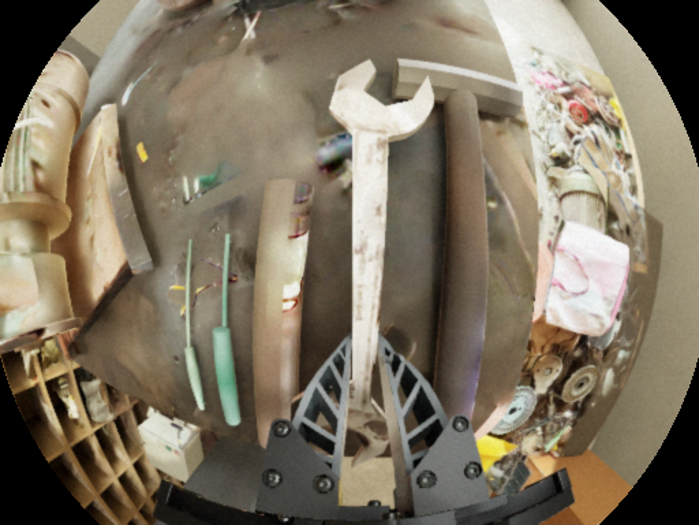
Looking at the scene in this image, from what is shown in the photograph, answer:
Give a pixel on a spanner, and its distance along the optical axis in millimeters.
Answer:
[348,105], 115 millimeters

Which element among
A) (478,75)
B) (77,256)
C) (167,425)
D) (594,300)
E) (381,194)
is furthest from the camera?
(167,425)

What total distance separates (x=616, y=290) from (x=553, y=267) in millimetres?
302

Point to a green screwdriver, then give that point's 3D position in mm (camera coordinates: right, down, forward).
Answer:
(230, 402), at (-98, 115, 166)

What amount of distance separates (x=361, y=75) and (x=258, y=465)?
1.539 ft

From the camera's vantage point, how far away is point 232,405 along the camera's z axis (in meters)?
0.168

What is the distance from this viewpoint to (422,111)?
0.114 metres

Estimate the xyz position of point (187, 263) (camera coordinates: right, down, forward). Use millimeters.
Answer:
(-132, 1, 174)

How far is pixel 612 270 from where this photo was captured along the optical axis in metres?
0.560

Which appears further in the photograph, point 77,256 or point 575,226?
point 575,226

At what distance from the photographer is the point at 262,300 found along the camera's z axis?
146 millimetres

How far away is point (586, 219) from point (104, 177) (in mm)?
1383

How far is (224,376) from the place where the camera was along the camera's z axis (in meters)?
0.165

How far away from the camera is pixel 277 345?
14.6 centimetres

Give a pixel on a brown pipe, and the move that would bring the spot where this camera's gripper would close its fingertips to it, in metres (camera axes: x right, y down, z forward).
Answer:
[280,224], offset (-0.049, -0.061, 0.017)

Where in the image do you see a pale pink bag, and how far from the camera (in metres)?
[590, 270], 0.635 metres

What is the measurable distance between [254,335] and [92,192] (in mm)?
249

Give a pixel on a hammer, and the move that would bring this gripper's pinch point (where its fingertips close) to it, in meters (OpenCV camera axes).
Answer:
(471,316), offset (0.069, -0.004, 0.016)

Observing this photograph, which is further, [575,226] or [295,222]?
[575,226]

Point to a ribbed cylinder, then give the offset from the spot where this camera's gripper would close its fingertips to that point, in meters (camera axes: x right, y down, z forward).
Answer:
(579, 203), offset (0.978, -0.293, 0.598)

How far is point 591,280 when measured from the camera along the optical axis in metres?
0.631

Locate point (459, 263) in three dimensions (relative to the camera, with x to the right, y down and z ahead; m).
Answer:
(0.069, 0.000, 0.146)

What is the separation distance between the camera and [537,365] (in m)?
0.798
